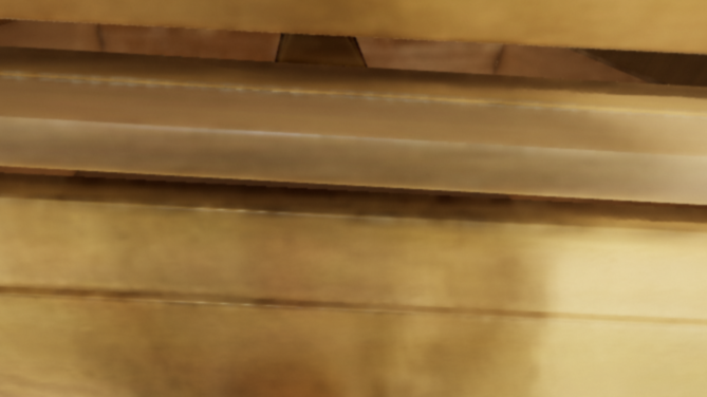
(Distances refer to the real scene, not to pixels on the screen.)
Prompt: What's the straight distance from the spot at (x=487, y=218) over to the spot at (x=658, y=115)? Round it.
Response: about 4 cm

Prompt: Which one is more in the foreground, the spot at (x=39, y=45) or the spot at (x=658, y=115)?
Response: the spot at (x=658, y=115)

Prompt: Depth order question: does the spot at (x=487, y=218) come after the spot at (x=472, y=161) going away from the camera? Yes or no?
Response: yes

